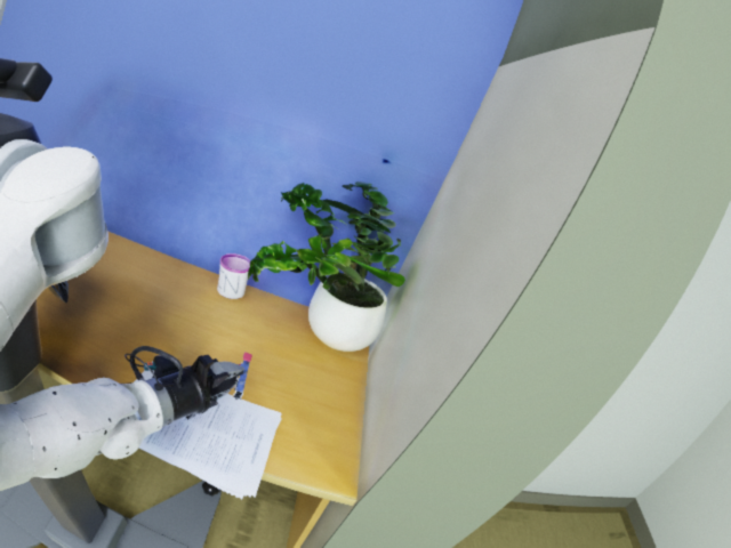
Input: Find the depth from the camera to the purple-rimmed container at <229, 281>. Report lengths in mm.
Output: 942
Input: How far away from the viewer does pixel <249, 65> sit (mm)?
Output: 807
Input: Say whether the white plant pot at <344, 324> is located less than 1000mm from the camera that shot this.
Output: Yes
